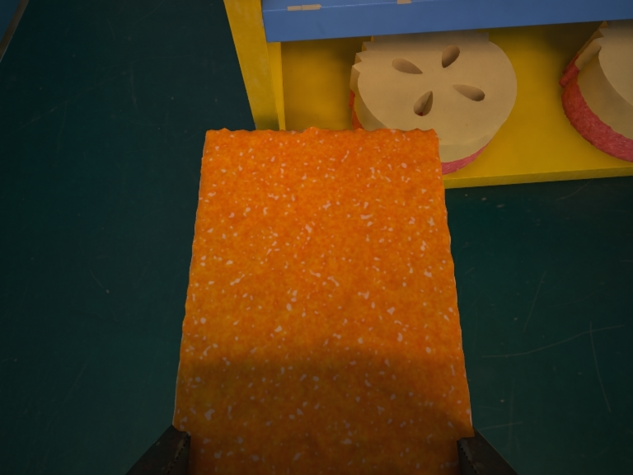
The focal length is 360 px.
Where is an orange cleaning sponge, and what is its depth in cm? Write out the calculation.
Location: (274, 300)
Edge pixels: (186, 300), (457, 300)
Apparent span = 457 - 186 = 271 px
Real span ≈ 6.7 cm
Distance = focal length * real span / apparent span = 360 * 6.7 / 271 = 8.9 cm
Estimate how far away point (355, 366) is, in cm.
8.5
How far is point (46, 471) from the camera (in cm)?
20.0
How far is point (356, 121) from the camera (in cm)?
24.1
